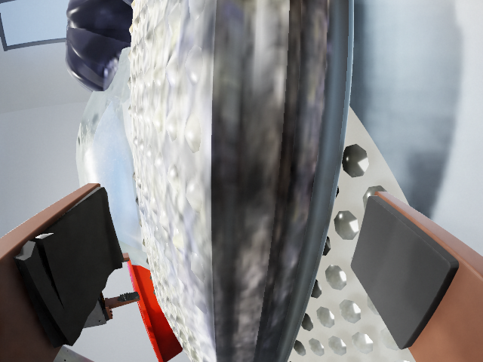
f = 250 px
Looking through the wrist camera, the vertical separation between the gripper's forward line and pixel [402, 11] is 3 in up.
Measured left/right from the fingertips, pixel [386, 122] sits 2 in to the right.
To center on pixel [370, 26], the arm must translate right.
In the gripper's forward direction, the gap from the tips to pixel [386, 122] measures 1 in.
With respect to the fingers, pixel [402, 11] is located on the right.
